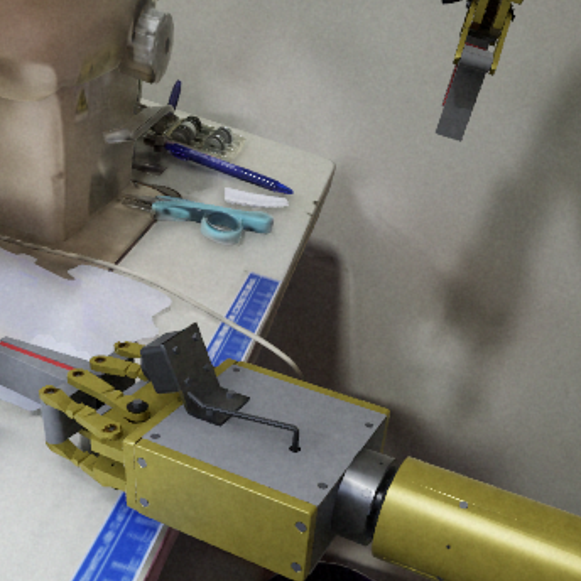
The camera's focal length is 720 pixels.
How far away does the silver dial at pixel (151, 27) sit from the point where this was shot?
Options: 126.4 cm | 276.1 cm | 57.9 cm
57.9 cm
distance from camera to the light blue thread snips at pixel (254, 218)?
Options: 131.3 cm | 66.1 cm | 33.3 cm
66.1 cm
Tell me the distance from the camera to point (255, 534).
Options: 44.6 cm | 29.4 cm
29.4 cm
